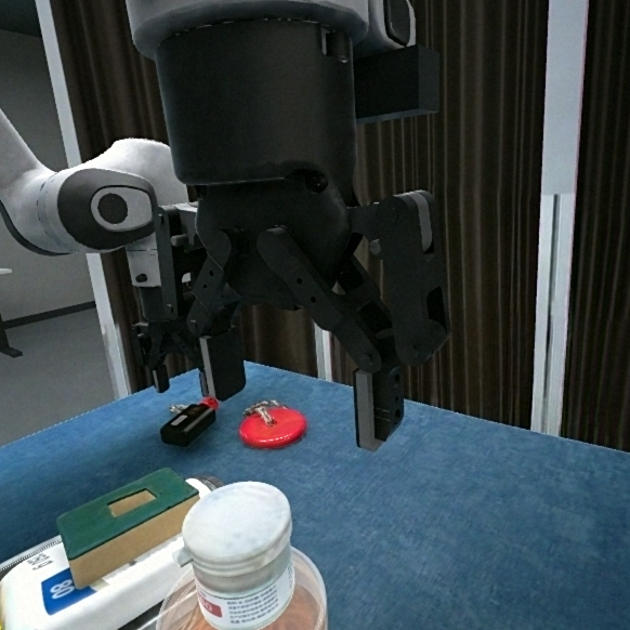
- How far is the spot at pixel (309,309) from me, looking through this camera? Use a full sentence.
- Seen from the camera, the spot at pixel (309,309) lies at a depth of 0.167 m.
- How far is the small white jar at pixel (244,607) from where the picture was taken? Use a full sentence.
- The picture puts the small white jar at pixel (244,607) at a depth of 0.194 m.
- Tell me if the red disc at pixel (256,423) is farther away than the spot at pixel (118,611). True or false?
- True
- Nearer to camera: the spot at pixel (208,527), or the spot at pixel (416,252)? Use a full sentence.
- Of the spot at pixel (208,527) and the spot at pixel (416,252), the one in front from the camera's view is the spot at pixel (416,252).
